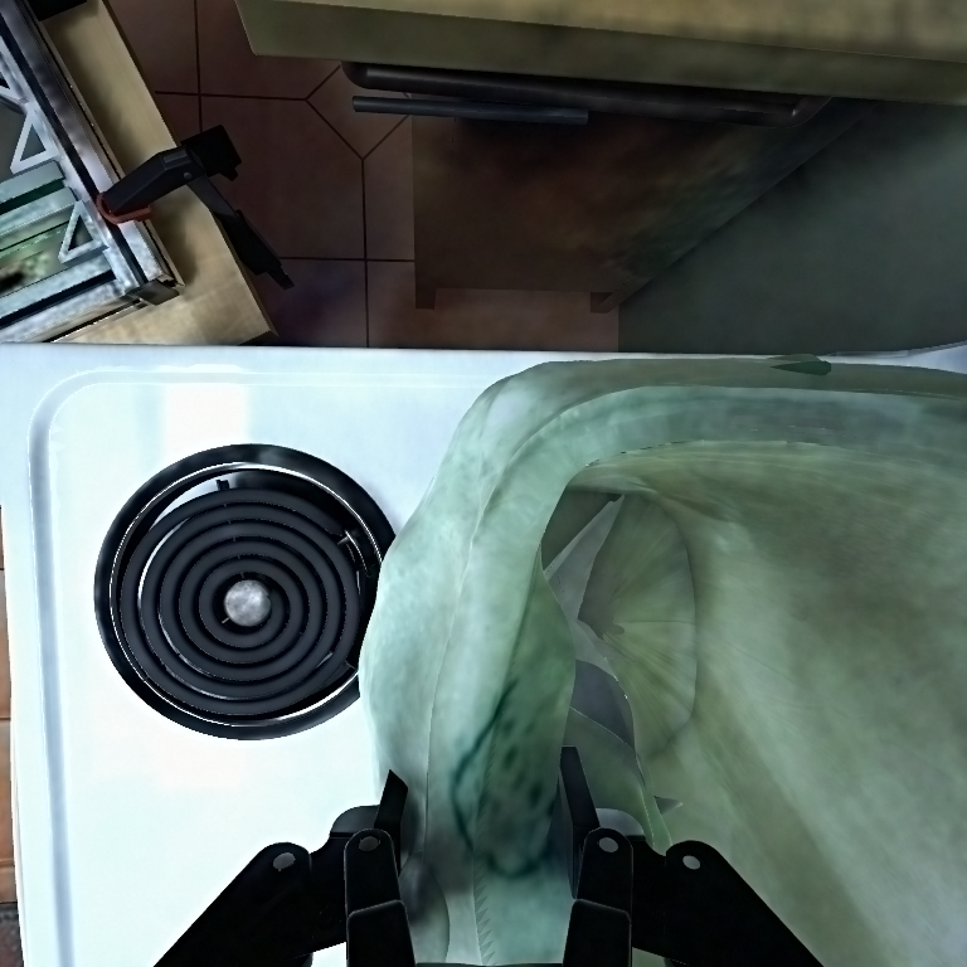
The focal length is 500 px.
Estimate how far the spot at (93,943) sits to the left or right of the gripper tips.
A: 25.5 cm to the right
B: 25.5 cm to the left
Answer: B
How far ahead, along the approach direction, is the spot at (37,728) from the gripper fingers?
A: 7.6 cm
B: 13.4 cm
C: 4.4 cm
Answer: B
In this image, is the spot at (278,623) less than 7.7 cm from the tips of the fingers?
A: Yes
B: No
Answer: B
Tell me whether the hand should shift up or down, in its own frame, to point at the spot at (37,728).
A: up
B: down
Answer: B
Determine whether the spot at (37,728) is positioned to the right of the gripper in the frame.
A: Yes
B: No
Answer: B
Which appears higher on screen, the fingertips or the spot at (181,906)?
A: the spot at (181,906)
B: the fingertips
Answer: B
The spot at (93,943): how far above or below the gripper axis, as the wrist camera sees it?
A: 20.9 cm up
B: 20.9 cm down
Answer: B
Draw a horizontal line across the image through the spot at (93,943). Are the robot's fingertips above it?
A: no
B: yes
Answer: B
